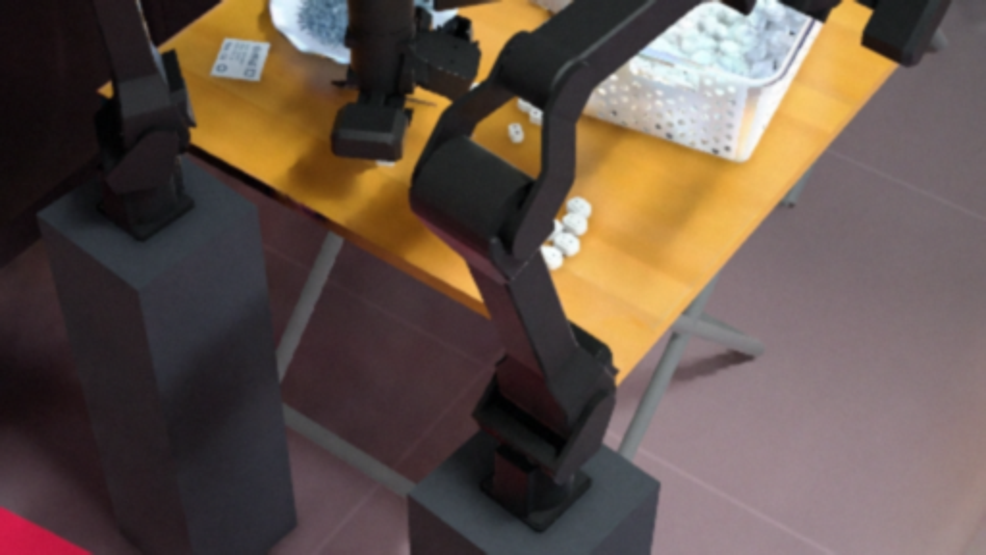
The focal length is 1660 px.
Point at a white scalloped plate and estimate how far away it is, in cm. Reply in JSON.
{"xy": [289, 29], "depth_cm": 164.9}
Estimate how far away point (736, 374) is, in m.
2.03
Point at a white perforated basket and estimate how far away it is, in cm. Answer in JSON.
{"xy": [755, 106], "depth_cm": 148.1}
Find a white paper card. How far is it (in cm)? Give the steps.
Pixel: (241, 60)
Endpoints: (217, 56), (263, 62)
Apparent span = sqrt((263 - 217)**2 + (62 - 56)**2) = 46 px
True span ~ 4.7 cm
Depth = focal length * true span / apparent span = 1660 * 4.7 / 46 = 169.6 cm
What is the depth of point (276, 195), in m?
1.52
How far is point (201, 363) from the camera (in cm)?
155.6
